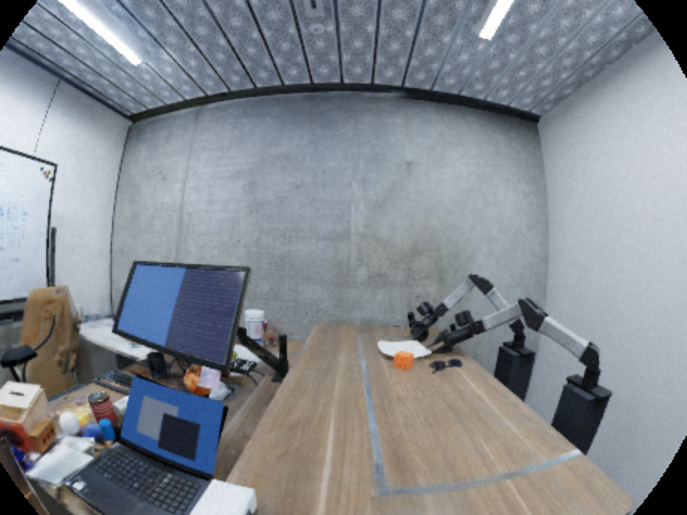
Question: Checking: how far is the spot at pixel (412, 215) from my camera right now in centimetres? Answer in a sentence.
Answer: Relative to the camera, the spot at pixel (412, 215) sits at a depth of 160 centimeters.

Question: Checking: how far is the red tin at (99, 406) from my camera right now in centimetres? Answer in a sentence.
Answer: Relative to the camera, the red tin at (99, 406) sits at a depth of 45 centimeters.

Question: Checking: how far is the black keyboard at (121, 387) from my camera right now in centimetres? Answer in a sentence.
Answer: Relative to the camera, the black keyboard at (121, 387) sits at a depth of 66 centimeters.

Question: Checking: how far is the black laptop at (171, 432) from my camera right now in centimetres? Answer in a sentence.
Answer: Relative to the camera, the black laptop at (171, 432) sits at a depth of 46 centimeters.

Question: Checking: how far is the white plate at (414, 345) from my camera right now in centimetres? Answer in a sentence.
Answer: Relative to the camera, the white plate at (414, 345) sits at a depth of 118 centimeters.

